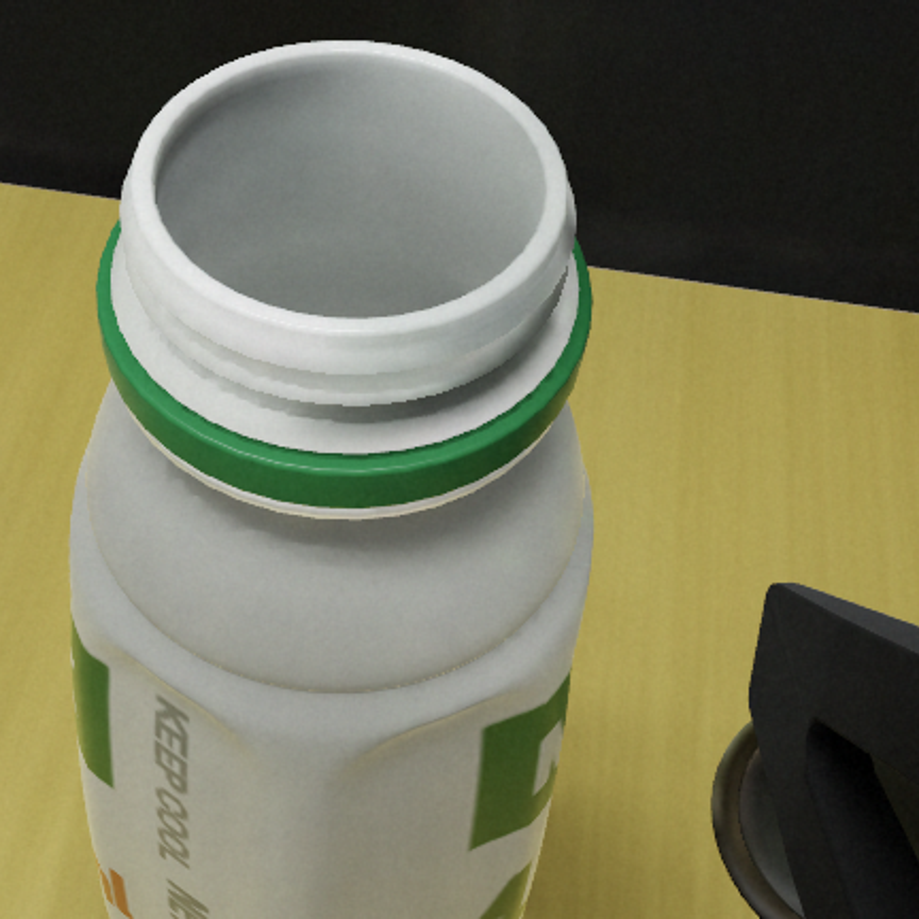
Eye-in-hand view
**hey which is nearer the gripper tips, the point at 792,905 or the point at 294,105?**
point at 294,105

